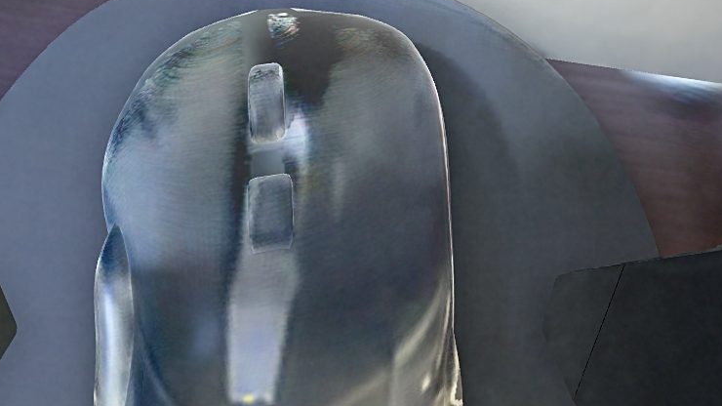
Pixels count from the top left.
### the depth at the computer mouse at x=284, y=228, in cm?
8.6

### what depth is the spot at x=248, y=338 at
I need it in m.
0.080

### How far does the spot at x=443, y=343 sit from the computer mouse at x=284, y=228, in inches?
1.2

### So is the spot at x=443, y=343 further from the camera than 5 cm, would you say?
yes

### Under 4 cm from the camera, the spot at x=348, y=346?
no

